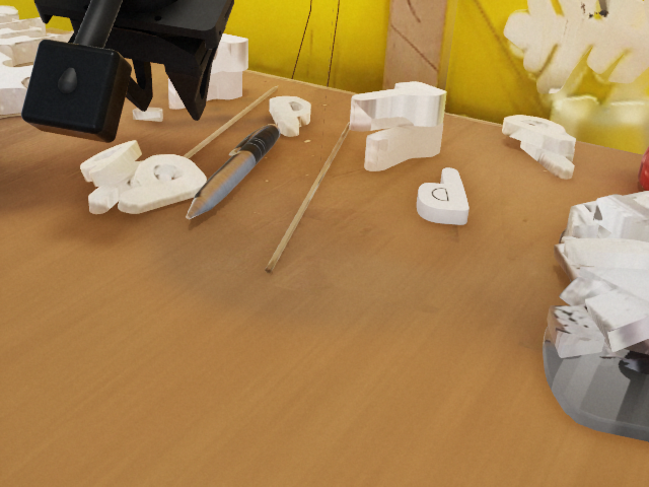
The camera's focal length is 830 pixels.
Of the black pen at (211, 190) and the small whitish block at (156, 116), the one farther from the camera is the small whitish block.
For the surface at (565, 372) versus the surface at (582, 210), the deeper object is the surface at (582, 210).
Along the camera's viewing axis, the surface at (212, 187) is 47.6 cm out.
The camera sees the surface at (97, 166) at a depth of 48.8 cm.
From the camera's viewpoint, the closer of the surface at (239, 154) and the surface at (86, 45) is the surface at (86, 45).
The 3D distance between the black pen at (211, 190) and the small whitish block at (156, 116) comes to 15.4 cm.
